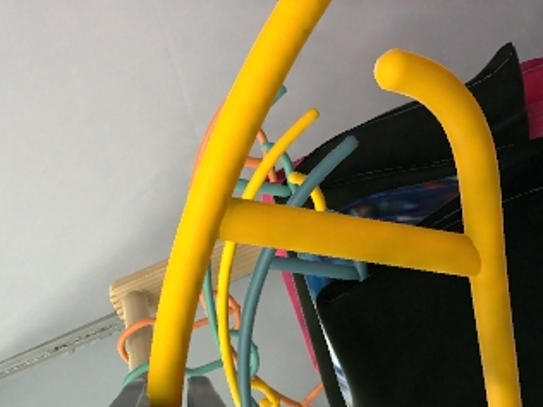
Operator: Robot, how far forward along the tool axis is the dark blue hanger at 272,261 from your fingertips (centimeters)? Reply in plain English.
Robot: 14.2 centimeters forward.
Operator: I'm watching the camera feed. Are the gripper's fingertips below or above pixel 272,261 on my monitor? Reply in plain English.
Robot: The gripper's fingertips appear below pixel 272,261 in the image.
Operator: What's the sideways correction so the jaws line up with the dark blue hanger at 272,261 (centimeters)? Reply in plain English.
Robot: 5.4 centimeters right, more or less.
